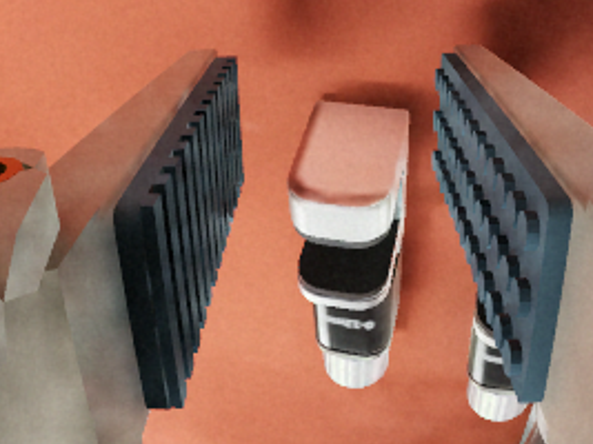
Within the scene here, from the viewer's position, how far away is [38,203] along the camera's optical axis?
0.130ft

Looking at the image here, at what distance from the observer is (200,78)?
88mm

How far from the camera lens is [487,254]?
0.072m

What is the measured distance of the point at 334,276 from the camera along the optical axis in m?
0.125

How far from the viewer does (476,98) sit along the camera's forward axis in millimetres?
76

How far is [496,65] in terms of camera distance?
8.8cm

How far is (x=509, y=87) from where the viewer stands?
0.077 metres

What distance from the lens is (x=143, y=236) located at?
2.11 inches

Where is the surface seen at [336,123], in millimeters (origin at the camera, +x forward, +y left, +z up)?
(120, -7, 16)

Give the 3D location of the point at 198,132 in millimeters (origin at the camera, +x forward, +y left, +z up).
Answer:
(72, 10, 9)

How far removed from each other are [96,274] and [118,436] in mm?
13

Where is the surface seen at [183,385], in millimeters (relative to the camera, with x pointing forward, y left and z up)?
(61, 10, -14)

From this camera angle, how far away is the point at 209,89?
8.3cm
